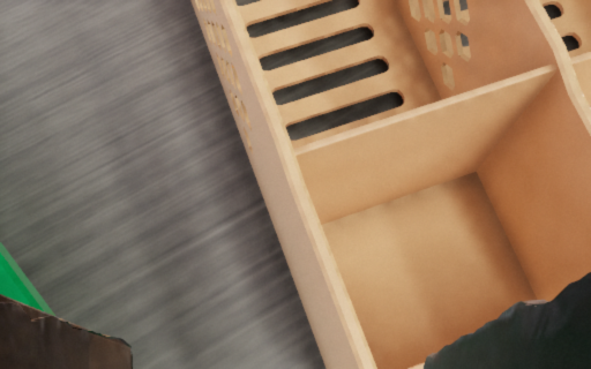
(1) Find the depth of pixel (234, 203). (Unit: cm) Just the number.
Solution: 26.6
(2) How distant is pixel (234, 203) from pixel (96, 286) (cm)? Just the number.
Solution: 6.0
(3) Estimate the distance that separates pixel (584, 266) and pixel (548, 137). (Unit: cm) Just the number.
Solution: 4.1
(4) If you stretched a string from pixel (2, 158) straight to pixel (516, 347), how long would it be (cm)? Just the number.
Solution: 24.9
